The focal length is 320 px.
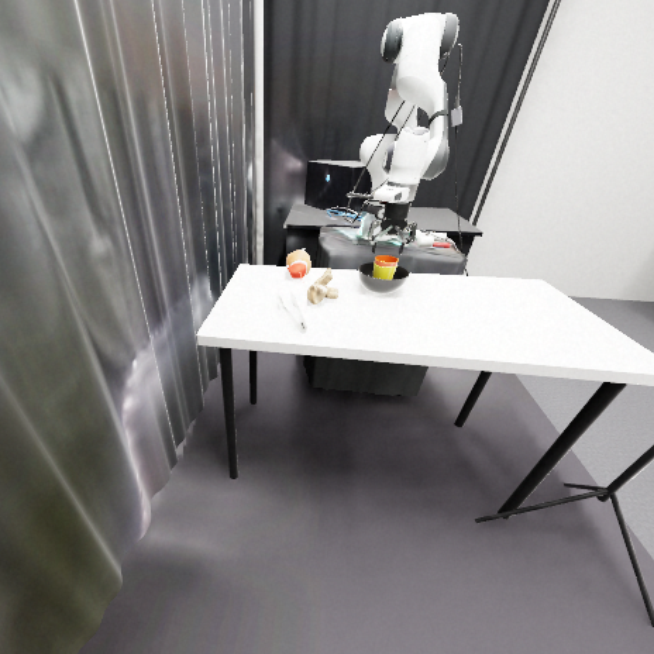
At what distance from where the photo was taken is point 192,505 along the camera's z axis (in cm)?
109.8

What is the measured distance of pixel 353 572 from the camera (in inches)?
40.86

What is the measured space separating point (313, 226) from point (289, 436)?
1.361 meters

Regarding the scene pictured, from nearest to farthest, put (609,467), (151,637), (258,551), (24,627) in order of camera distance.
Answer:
(24,627) → (151,637) → (258,551) → (609,467)

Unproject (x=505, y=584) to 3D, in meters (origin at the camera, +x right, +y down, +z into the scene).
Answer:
(0.542, 0.882, 1.134)

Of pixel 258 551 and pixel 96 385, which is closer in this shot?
pixel 96 385

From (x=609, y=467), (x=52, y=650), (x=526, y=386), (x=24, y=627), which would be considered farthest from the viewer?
(x=526, y=386)

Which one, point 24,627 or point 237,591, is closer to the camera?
point 24,627

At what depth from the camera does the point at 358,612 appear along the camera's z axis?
941 millimetres

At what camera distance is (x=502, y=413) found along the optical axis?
1.924m

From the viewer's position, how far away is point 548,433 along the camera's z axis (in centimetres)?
184.4

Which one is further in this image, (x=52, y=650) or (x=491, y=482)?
(x=491, y=482)

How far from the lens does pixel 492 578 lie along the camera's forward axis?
3.740 feet

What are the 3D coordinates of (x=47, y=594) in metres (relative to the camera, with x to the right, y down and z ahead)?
(-0.653, 0.630, 0.526)

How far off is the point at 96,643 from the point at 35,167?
1249 mm

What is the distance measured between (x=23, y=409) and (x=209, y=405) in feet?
3.761

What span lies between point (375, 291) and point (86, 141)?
0.924 meters

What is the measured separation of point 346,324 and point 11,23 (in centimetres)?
92.1

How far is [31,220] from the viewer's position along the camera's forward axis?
19.62 inches

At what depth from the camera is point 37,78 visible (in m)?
0.528

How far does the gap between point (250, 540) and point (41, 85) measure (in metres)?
1.355

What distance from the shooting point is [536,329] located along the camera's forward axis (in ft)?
3.694

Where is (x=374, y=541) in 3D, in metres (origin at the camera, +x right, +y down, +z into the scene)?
(0.134, 0.812, 1.150)
